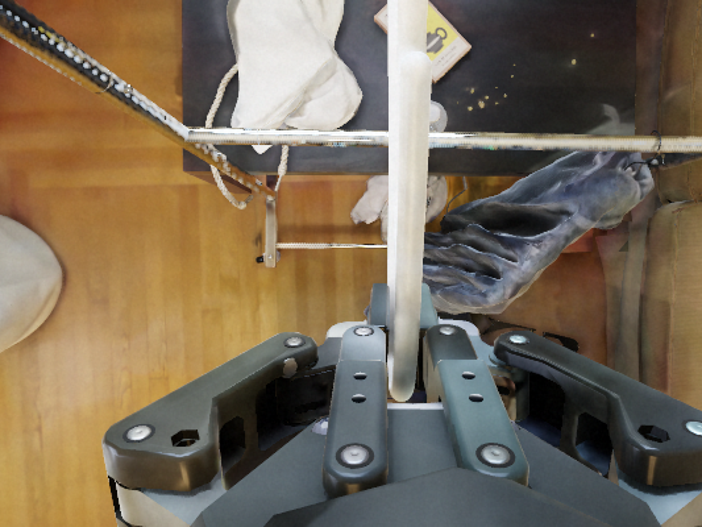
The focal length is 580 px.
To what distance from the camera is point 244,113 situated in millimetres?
1111

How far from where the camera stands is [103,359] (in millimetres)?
1638

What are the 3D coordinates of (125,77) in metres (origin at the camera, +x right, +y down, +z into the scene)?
(-0.621, -0.514, 1.618)

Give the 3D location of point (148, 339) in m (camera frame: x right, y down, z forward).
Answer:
(-0.565, 0.211, 1.634)

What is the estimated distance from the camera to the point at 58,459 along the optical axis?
64.86 inches

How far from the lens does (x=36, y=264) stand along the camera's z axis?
153.9 centimetres

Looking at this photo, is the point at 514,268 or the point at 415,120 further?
the point at 514,268

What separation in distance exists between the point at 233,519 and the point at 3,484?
1.911 metres

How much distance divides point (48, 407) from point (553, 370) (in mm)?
1792

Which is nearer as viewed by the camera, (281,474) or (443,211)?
(281,474)

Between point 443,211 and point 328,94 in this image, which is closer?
point 328,94

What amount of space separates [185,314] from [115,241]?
279 mm

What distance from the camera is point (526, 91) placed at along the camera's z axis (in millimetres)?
1147

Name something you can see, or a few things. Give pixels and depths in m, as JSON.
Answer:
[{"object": "white clothes hanger", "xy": [411, 45], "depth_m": 0.132}, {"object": "clothes rack", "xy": [23, 36], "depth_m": 0.395}]

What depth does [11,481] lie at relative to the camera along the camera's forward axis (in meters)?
1.652

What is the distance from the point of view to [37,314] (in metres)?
1.540

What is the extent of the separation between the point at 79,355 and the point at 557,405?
170.9 centimetres

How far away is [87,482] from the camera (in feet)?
5.404
